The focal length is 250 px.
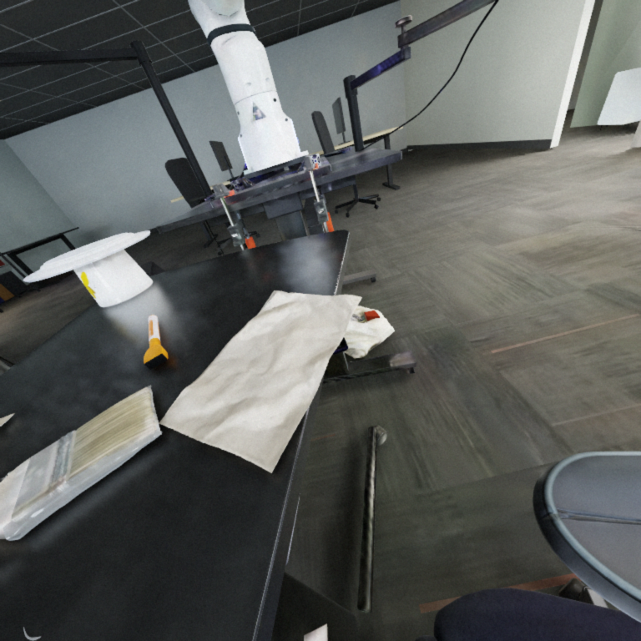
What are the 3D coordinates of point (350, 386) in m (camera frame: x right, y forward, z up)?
(0.127, 1.026, -0.277)

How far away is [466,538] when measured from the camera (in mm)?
588

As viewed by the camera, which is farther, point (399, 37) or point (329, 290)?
point (399, 37)

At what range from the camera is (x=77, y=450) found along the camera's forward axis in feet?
0.534

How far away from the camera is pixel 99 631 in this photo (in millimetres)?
99

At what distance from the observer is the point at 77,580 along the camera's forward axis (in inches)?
4.53

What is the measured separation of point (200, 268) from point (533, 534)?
0.939 m

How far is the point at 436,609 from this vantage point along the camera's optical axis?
20.34 inches

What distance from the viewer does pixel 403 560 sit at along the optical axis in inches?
23.09

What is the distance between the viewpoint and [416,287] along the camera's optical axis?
1.480m

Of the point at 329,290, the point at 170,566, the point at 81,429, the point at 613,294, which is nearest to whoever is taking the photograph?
the point at 170,566

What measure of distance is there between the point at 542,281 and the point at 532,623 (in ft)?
4.772

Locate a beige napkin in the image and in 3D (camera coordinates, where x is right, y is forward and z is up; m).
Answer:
(294, 360), at (-0.020, 0.191, -0.031)

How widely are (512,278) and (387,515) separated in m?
1.305

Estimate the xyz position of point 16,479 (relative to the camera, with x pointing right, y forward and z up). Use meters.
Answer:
(-0.193, 0.156, -0.101)

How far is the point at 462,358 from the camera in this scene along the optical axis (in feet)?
3.263

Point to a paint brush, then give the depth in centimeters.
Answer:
(57, 486), 14.3 centimeters

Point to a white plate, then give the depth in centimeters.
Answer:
[92,252], 37.0 centimeters

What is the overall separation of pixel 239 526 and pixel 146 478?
0.243 ft

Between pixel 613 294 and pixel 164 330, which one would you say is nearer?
pixel 164 330
